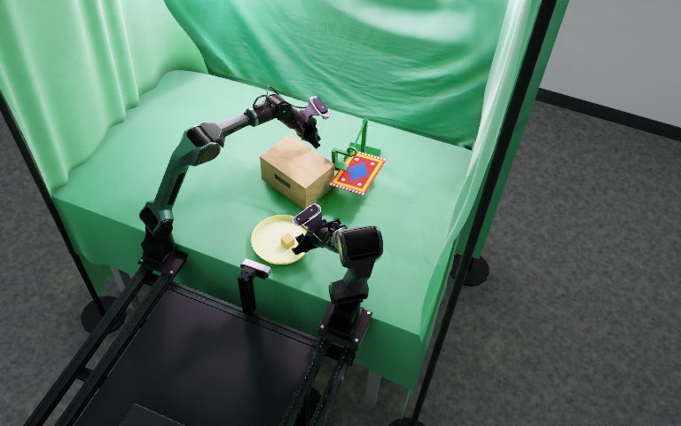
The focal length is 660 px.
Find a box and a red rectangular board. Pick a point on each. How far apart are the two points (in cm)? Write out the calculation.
Box: pixel (294, 174), depth ≈ 206.9 cm
Red rectangular board: pixel (360, 173), depth ≈ 210.7 cm
Offset across the image ≈ 20.7 cm
Depth offset = 210.7 - 206.9 = 3.8 cm
Distance = √(offset across the image² + depth offset²) = √(20.7² + 3.8²) = 21.0 cm
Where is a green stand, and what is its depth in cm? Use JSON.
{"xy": [363, 138], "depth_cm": 218.9}
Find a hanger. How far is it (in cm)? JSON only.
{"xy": [337, 167], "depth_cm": 212.2}
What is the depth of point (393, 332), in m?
1.892
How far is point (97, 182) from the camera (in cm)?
216.4
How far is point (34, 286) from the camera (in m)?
2.777
